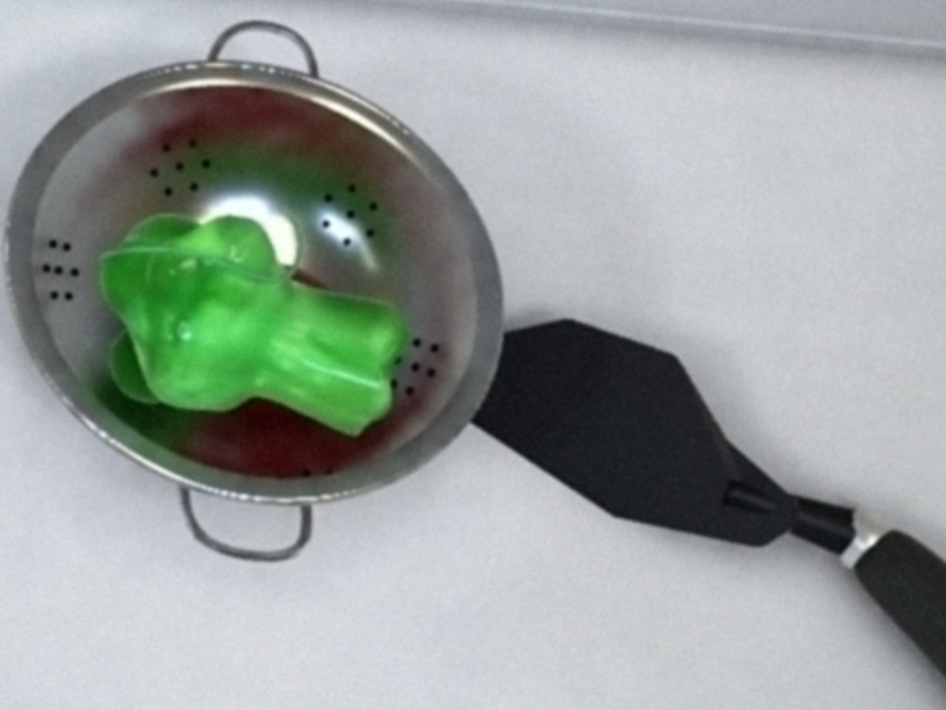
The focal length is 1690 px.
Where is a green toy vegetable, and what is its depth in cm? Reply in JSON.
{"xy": [198, 352], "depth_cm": 31.8}
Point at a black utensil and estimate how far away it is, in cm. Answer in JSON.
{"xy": [565, 397], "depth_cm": 38.5}
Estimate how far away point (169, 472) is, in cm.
31.0
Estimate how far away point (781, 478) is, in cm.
38.8
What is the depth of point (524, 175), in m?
0.426
